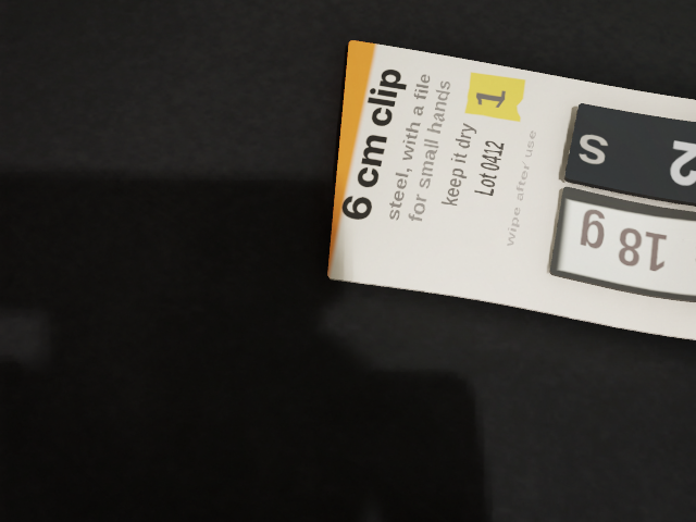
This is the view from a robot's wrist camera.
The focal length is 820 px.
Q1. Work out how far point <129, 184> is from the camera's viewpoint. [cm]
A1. 19.6

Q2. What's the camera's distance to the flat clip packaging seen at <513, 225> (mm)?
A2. 185

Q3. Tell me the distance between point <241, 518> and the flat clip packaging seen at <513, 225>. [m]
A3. 0.086

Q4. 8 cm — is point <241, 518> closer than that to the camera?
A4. Nope.

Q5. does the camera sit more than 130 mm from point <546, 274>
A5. Yep.

